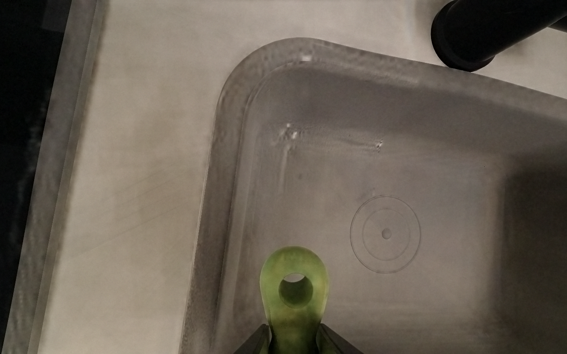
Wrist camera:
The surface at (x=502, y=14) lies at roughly 9.3 centimeters from the camera.
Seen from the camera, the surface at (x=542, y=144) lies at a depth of 15.6 centimeters.
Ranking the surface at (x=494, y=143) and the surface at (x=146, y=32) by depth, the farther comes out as the surface at (x=494, y=143).
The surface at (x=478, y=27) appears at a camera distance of 10.2 centimeters.
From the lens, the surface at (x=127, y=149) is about 9.6 centimeters away.
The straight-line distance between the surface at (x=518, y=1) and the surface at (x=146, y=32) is 14.3 centimeters.
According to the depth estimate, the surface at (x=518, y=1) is 8.7 centimeters from the camera.
